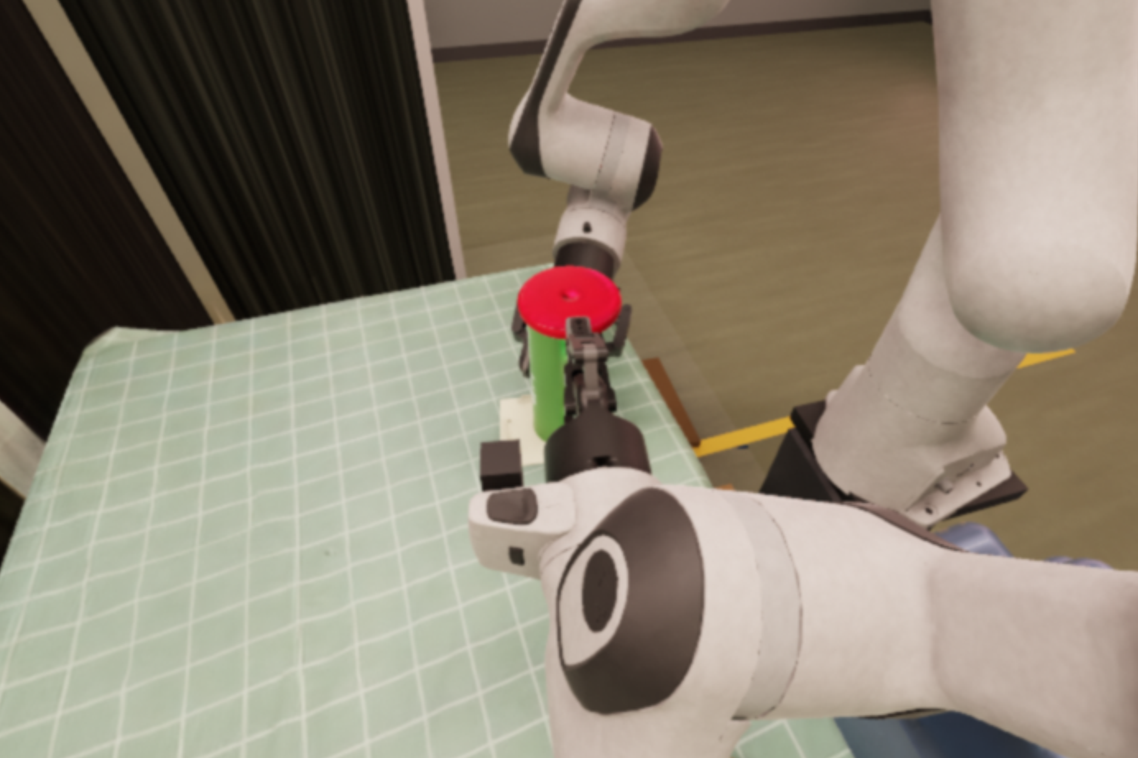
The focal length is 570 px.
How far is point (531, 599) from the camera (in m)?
0.565
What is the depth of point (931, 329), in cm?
51.0
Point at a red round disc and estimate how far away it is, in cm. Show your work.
Position in the image: (566, 291)
Endpoints: (518, 303), (621, 303)
Size in the image = 621 − 518 = 103 px
True size ≈ 9.5 cm
Distance from the camera = focal length × true size ÷ size in the image = 570 × 9.5 ÷ 103 = 52.6 cm
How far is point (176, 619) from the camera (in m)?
0.540
